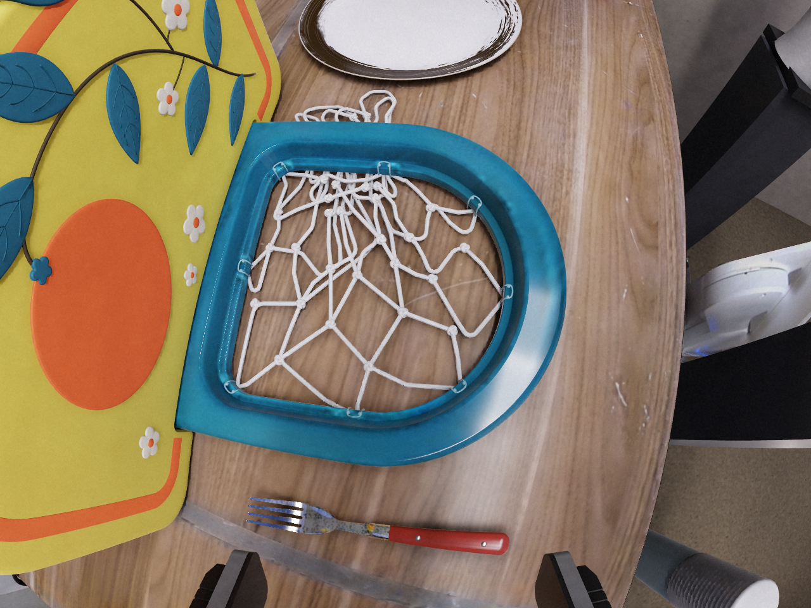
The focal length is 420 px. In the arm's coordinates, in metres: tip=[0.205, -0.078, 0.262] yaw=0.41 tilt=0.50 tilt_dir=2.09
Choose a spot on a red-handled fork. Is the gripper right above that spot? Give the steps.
Red-handled fork: pixel (424, 536)
Spot straight below the gripper: (418, 482)
Gap right in the image ~ 0.005 m
Gap up in the image ~ -0.039 m
Image right, in the arm's axes = (cos(yaw), sin(yaw)) = (cos(0.41), sin(0.41)) = (0.917, 0.399)
Image up, in the arm's axes = (-sin(yaw), cos(yaw)) = (-0.399, 0.917)
Move = gap right * image right + gap up * image up = 0.005 * (0.917, 0.399) + (-0.039) * (-0.399, 0.917) = (0.020, -0.034) m
New position = tip + move = (0.205, -0.078) + (0.020, -0.034) = (0.225, -0.112) m
Length of the move = sqrt(0.020**2 + (-0.034)**2) = 0.039 m
Lined up (within 0.02 m)? 0.039 >= 0.02, so no
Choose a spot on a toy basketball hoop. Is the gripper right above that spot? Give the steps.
Toy basketball hoop: pixel (106, 335)
Spot straight below the gripper: (418, 482)
Gap right in the image ~ -0.169 m
Gap up in the image ~ 0.082 m
Image right, in the arm's axes = (cos(yaw), sin(yaw)) = (cos(0.41), sin(0.41)) = (0.917, 0.399)
Image up, in the arm's axes = (-sin(yaw), cos(yaw)) = (-0.399, 0.917)
Move = gap right * image right + gap up * image up = -0.169 * (0.917, 0.399) + 0.082 * (-0.399, 0.917) = (-0.188, 0.008) m
New position = tip + move = (0.205, -0.078) + (-0.188, 0.008) = (0.017, -0.070) m
Length of the move = sqrt((-0.188)**2 + 0.008**2) = 0.188 m
Lined up (within 0.02 m)? 0.188 >= 0.02, so no
